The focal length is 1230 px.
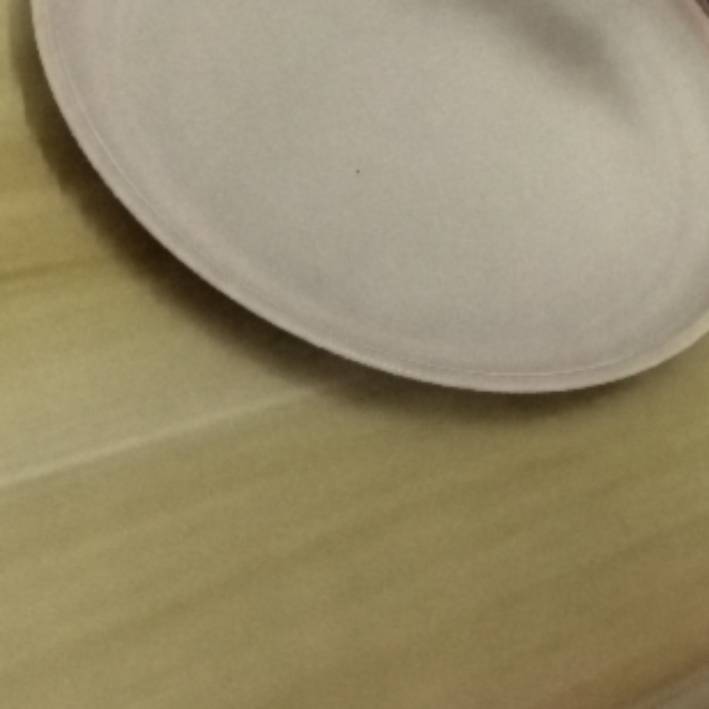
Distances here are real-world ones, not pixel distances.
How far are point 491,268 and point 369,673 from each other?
4.36 inches

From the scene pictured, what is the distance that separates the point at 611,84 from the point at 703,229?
5.8 cm

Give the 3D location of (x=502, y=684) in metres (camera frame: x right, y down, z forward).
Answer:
(0.032, 0.070, 0.255)

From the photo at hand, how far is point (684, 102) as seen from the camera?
35.7 cm

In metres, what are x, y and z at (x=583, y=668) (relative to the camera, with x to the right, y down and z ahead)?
(0.050, 0.069, 0.262)

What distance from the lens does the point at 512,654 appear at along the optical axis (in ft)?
0.850

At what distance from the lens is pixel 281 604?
0.821 feet

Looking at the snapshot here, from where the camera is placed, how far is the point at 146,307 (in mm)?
278

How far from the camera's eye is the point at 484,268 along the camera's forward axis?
0.309m

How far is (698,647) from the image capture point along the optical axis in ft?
0.897

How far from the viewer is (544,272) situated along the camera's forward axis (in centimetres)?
31.4

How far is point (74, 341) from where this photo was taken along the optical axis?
269 millimetres

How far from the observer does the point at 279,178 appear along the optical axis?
0.997ft

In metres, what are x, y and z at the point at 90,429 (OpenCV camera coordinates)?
(-0.054, 0.016, 0.259)
